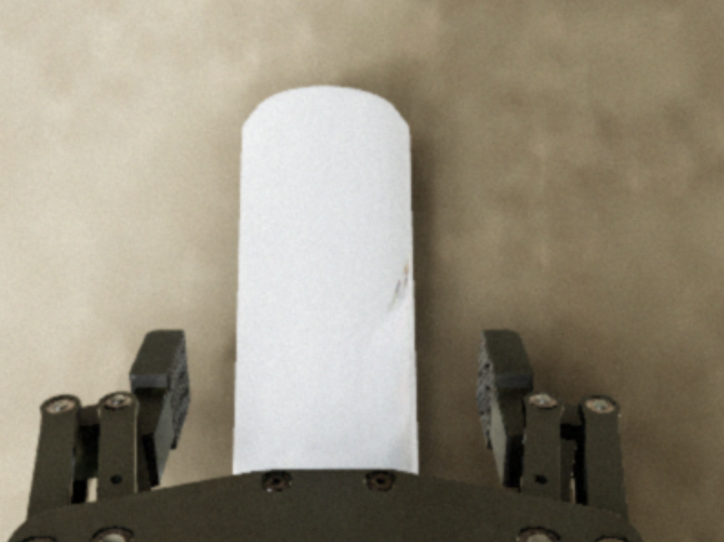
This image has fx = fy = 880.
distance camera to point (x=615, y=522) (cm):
13
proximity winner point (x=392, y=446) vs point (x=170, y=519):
point (x=170, y=519)
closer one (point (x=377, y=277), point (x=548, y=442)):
point (x=548, y=442)
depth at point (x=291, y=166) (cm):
19
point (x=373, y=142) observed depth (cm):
19
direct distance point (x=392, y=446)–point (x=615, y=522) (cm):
6
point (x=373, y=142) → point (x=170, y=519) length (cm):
9
